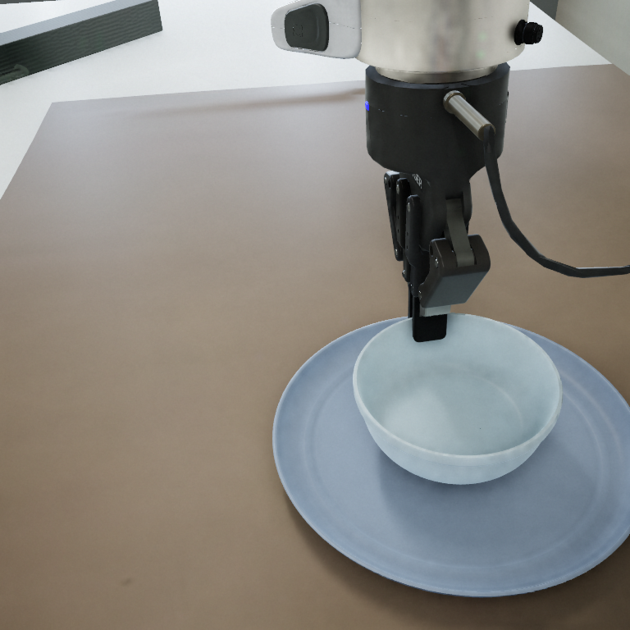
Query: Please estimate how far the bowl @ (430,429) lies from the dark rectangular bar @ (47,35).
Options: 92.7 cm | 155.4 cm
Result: 92.7 cm
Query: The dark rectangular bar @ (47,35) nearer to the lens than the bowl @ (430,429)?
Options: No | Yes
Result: No
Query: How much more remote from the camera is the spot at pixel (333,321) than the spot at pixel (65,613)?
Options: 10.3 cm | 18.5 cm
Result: 18.5 cm
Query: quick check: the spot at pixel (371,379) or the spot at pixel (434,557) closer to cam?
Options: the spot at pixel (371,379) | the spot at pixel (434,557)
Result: the spot at pixel (434,557)
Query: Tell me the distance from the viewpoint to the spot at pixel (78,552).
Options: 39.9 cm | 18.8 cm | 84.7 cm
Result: 39.9 cm
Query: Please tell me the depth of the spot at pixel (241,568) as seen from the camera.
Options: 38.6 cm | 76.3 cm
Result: 38.6 cm
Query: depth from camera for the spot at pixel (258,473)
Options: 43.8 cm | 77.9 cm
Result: 43.8 cm
